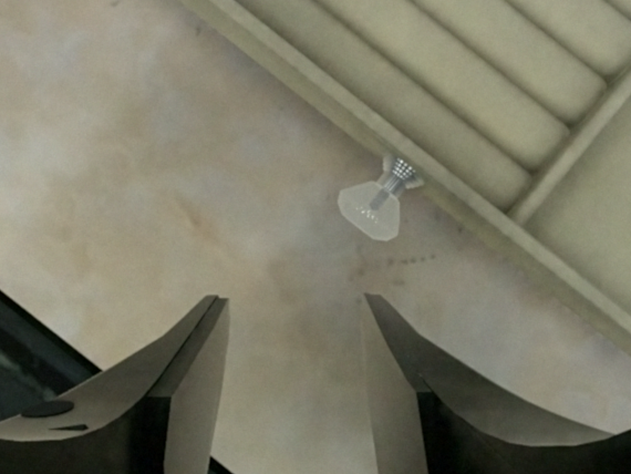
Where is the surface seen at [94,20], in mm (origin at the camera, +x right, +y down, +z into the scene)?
(-79, -77, 189)

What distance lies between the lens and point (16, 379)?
190mm

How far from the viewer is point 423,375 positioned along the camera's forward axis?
3.53 inches

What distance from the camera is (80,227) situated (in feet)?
0.62

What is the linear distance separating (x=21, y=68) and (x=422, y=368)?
0.586 ft

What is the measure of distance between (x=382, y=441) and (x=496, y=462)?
0.06 m

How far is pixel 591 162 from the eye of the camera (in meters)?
0.15

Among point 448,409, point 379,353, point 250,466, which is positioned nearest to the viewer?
point 448,409

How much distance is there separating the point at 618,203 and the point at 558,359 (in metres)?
0.07

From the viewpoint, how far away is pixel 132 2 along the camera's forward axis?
0.620 ft

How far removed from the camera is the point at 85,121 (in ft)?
0.62

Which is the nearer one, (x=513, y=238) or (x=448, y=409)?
(x=448, y=409)

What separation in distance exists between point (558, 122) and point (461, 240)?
61 millimetres

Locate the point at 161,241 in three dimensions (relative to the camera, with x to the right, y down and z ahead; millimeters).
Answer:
(-56, 2, 189)

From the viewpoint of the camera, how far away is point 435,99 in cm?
13.7

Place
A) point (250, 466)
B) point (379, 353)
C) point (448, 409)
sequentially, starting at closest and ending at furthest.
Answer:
point (448, 409)
point (379, 353)
point (250, 466)

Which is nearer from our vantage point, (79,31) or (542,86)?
(542,86)

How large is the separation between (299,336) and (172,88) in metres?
0.10

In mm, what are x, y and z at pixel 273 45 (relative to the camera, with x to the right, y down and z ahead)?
(-10, -44, 122)

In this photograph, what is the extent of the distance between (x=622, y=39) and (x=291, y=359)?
0.14m

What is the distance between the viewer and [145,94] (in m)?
0.19

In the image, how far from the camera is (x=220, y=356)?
0.13 m
